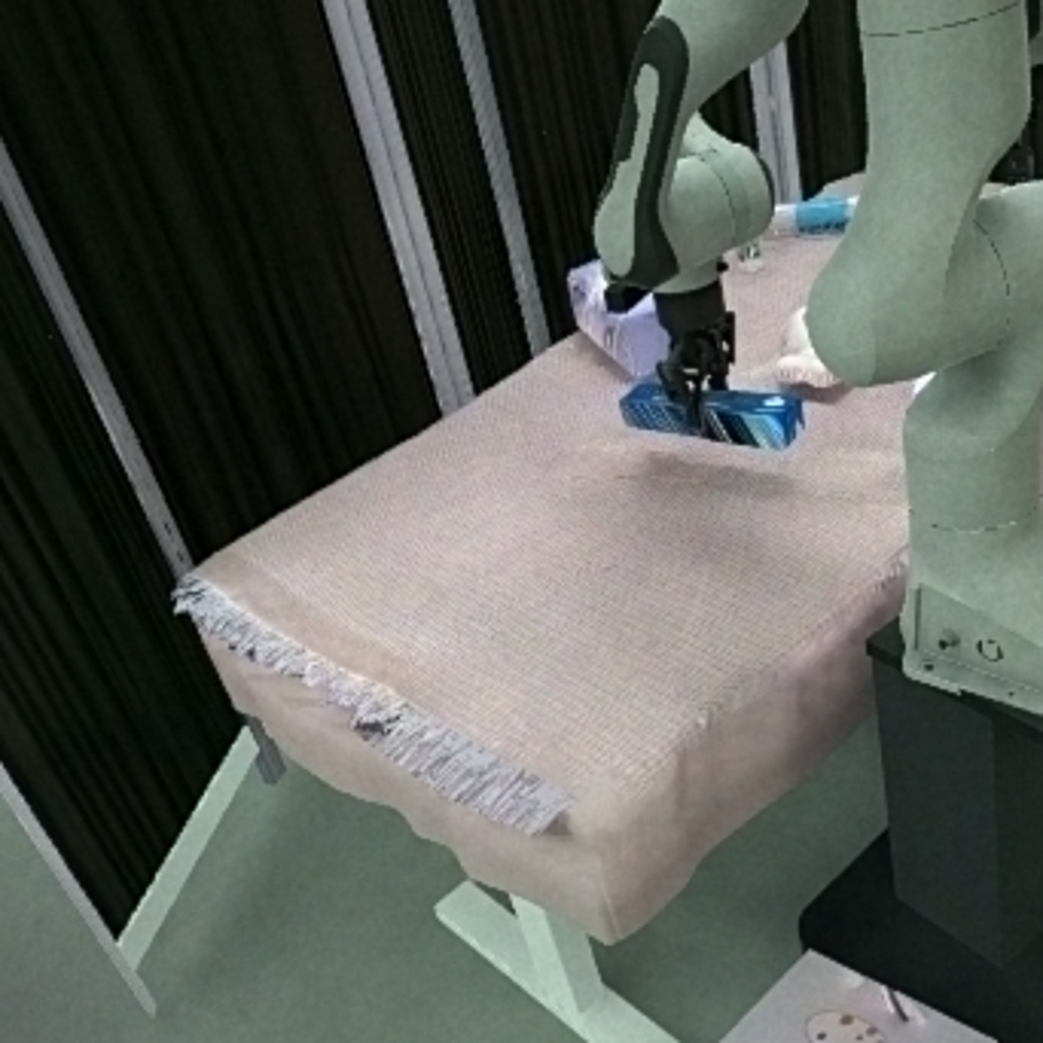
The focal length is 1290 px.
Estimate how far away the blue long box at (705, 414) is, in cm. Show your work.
True span ≈ 21.9 cm
Endpoints: (619, 407), (804, 424)
Apparent span = √((804 - 619)² + (424 - 407)²) = 186 px
Distance from the camera = focal length × true span / apparent span = 1290 × 21.9 / 186 = 151.9 cm
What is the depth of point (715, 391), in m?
1.47
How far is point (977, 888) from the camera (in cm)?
127.7
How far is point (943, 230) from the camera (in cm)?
90.2
